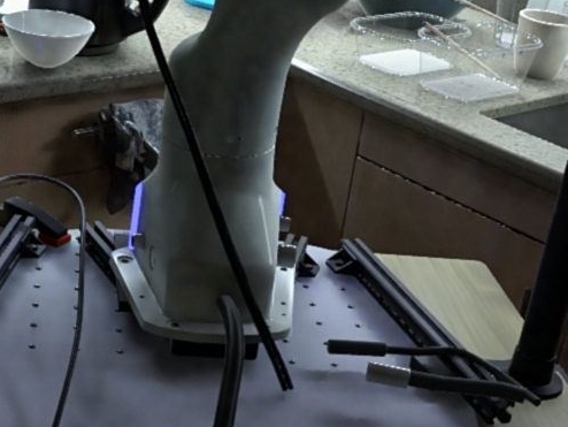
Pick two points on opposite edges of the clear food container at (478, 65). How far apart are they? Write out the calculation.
Actual size ≈ 17.2 cm
Edge pixels: (419, 62), (532, 60)
Apparent size = sqrt((532 - 419)^2 + (62 - 60)^2) = 113 px
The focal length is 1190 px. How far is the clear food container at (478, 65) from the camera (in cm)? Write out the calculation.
Distance from the camera = focal length * actual size / apparent size = 1190 * 17.2 / 113 = 181.1 cm
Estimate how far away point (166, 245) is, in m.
1.087
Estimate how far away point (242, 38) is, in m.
1.039
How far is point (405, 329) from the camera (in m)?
1.179
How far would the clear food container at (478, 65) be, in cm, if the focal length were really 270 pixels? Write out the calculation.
Distance from the camera = focal length * actual size / apparent size = 270 * 17.2 / 113 = 41.1 cm
